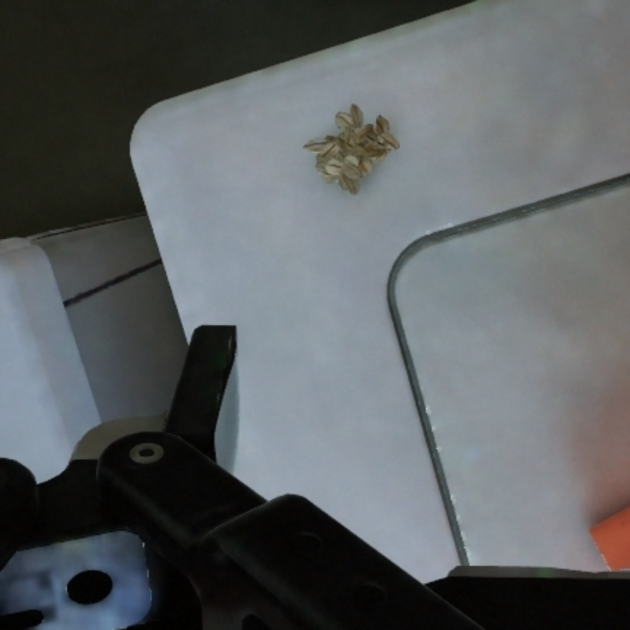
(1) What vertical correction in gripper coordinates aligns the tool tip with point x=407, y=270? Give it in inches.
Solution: You'd move 2.6 in down.
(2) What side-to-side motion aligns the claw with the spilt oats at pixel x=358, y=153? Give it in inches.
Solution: About 0.4 in to the left.
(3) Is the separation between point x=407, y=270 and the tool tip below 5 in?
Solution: No.
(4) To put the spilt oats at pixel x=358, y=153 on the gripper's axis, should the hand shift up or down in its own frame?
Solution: The gripper should go down.
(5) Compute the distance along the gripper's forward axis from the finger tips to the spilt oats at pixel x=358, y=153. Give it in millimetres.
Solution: 218 mm ahead.
